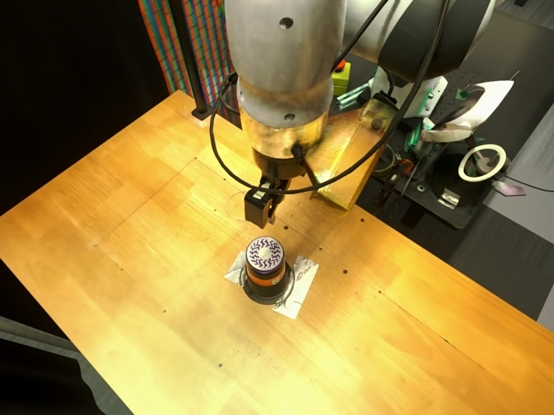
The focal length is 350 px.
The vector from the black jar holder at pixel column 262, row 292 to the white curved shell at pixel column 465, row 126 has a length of 50.4cm.
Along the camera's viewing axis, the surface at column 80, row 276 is 72.4cm out.
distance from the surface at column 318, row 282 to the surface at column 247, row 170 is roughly 32.6cm
